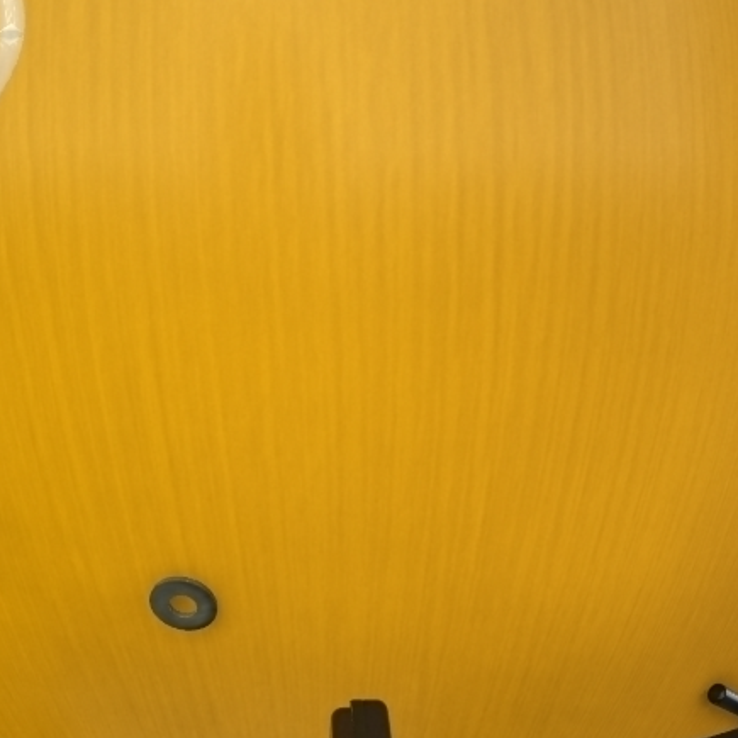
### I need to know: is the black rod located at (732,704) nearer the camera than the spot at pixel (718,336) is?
no

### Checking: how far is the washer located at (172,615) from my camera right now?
Looks like 0.141 metres.

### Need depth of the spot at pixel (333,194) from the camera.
It's roughly 0.115 metres from the lens.

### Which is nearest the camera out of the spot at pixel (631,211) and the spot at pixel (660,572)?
That's the spot at pixel (631,211).

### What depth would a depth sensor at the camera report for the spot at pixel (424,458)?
Estimated at 0.136 metres.

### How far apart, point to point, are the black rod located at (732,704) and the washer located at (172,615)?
Somewhere around 0.248 metres.

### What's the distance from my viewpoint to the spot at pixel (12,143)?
Roughly 0.102 metres from the viewpoint.

